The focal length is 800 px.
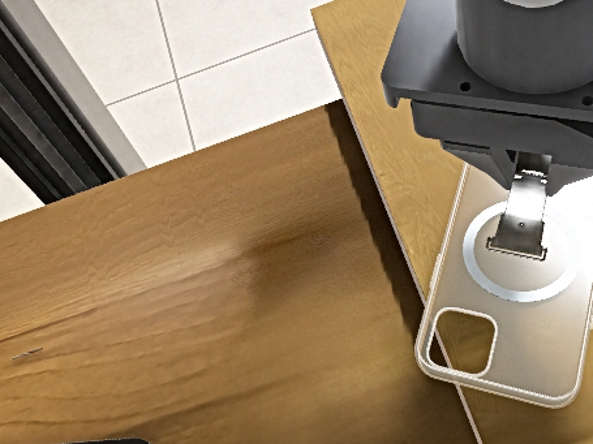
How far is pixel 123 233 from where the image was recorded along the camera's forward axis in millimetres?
515

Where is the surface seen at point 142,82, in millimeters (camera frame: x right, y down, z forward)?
(-311, -282, 1592)

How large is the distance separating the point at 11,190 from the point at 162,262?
1134 mm

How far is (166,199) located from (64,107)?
31.6 cm

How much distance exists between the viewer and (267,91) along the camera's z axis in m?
1.512

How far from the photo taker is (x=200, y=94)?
60.81 inches

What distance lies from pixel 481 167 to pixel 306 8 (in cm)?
133.2

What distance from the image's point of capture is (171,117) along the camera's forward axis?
1.531 m

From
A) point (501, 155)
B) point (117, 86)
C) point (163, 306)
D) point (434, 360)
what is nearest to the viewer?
point (501, 155)

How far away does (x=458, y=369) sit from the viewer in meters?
0.400

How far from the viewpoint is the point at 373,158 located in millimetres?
470

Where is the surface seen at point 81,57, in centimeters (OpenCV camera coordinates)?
(-45.6, -34.8, 166.5)

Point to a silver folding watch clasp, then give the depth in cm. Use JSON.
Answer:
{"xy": [514, 223], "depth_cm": 35.8}

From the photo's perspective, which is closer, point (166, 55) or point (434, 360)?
point (434, 360)

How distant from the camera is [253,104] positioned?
1504 mm

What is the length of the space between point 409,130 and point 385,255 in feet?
0.248

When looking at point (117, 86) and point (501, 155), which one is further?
point (117, 86)

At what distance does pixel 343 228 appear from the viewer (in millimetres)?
483
